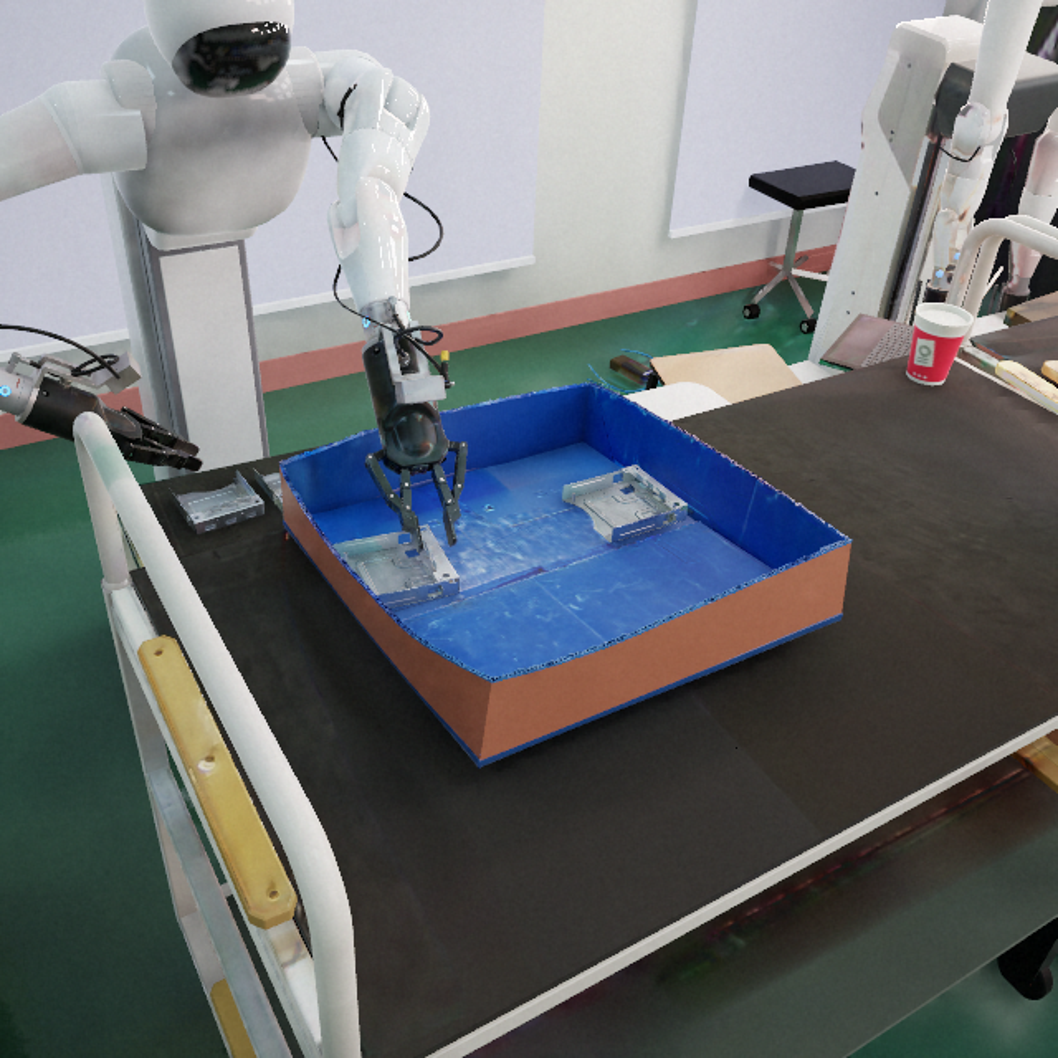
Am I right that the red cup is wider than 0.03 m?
Yes
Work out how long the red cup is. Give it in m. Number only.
0.13
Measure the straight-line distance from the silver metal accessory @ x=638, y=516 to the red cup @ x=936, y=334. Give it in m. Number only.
0.65
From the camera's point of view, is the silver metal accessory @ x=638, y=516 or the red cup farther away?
red cup
